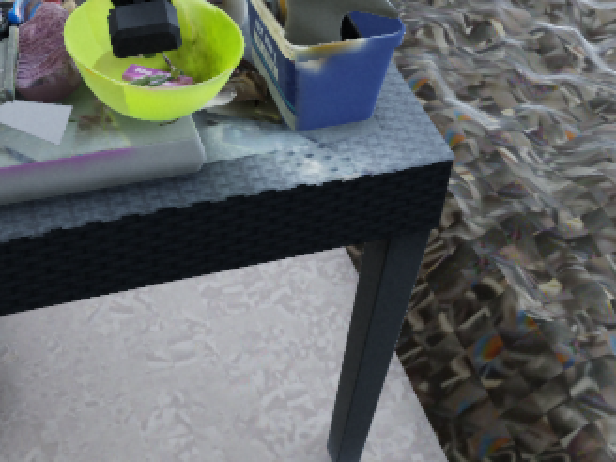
greater camera distance (the blue box at pixel <342, 32>, the spot at pixel <521, 333>) ... the spot at pixel <521, 333>
greater camera distance (the flat light grey sheet at pixel <51, 121>, the spot at pixel <500, 98>) ... the spot at pixel <500, 98>
greater camera distance (the spot at pixel <119, 173>, the spot at pixel <27, 427>) ... the spot at pixel <27, 427>
greater camera distance (the spot at pixel <241, 14>, the spot at pixel <551, 346>) ... the spot at pixel <551, 346>
Euclidean the flat light grey sheet at pixel <51, 121>–the spot at pixel <119, 173> ... 8.2 cm
the spot at pixel <352, 92> camera range ... 99.3 cm
